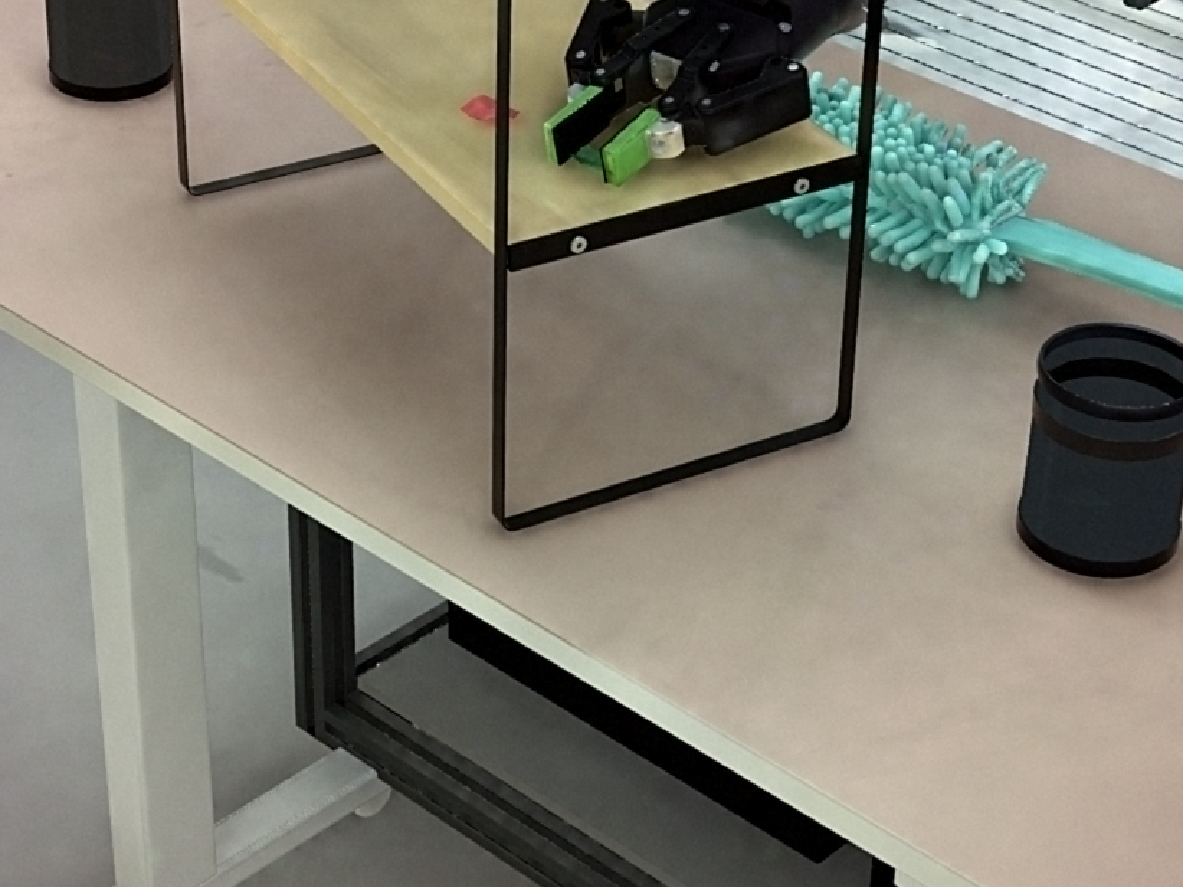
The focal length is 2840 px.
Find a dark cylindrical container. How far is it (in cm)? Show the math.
Location: (1094, 524)
Opposite edges: (1093, 577), (1126, 324)
Apparent span = sqrt((1126 - 1093)**2 + (577 - 324)**2) = 255 px
Real span ~ 12.5 cm
Depth = focal length * real span / apparent span = 2840 * 12.5 / 255 = 139.2 cm
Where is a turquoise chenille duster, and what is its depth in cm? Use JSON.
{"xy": [926, 215], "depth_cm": 160.3}
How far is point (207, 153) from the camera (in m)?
1.735
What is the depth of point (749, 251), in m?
1.647
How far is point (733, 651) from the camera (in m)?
1.323
